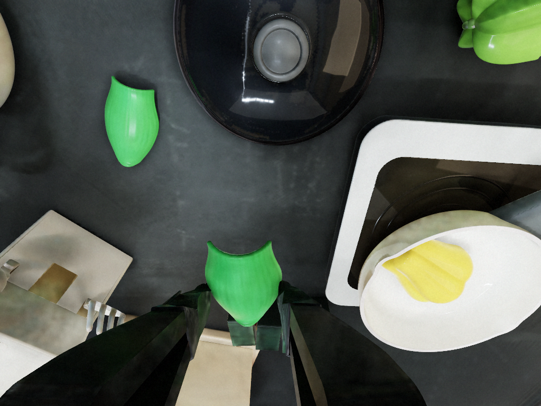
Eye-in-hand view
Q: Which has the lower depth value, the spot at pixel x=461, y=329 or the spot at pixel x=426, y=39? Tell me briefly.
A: The spot at pixel x=426, y=39 is closer to the camera.
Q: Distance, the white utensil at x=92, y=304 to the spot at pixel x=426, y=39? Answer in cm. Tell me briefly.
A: That's roughly 24.6 centimeters.
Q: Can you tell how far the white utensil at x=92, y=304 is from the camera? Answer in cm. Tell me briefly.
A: Roughly 16.6 centimeters from the viewpoint.
